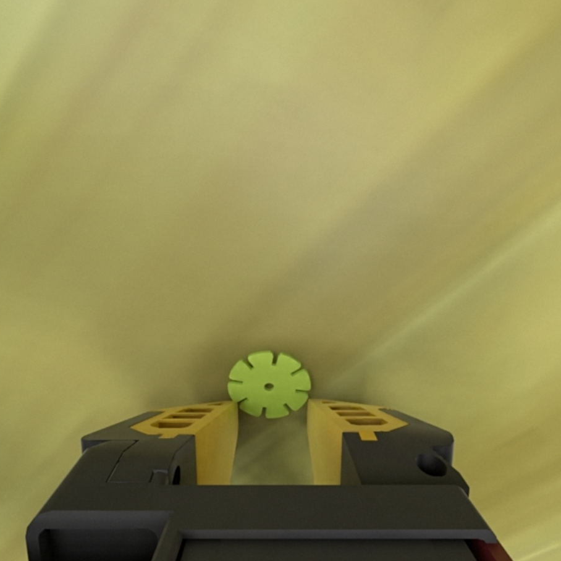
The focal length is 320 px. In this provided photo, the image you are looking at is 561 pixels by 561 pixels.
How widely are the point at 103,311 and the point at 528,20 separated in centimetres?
15.4

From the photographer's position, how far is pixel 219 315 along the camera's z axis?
0.388 feet

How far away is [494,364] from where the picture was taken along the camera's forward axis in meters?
0.127

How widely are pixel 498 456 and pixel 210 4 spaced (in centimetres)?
20.0

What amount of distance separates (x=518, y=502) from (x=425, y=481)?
150 mm

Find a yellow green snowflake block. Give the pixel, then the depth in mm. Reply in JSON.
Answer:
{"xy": [266, 398], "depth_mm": 131}

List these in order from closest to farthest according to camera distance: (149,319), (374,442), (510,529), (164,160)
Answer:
(374,442), (164,160), (149,319), (510,529)

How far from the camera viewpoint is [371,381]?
130 millimetres

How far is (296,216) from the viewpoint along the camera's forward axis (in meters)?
0.104

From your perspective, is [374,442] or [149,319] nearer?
[374,442]

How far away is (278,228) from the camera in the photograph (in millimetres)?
105

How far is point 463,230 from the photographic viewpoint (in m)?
0.105

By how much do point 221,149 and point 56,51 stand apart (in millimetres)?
49

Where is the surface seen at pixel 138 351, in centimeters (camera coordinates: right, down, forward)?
(-5.5, 2.8, 12.5)

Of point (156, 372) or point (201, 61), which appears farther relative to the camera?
point (156, 372)

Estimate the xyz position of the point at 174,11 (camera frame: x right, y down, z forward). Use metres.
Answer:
(-0.027, -0.069, 0.083)

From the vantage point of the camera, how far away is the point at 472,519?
0.158 ft

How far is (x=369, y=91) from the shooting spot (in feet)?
0.295
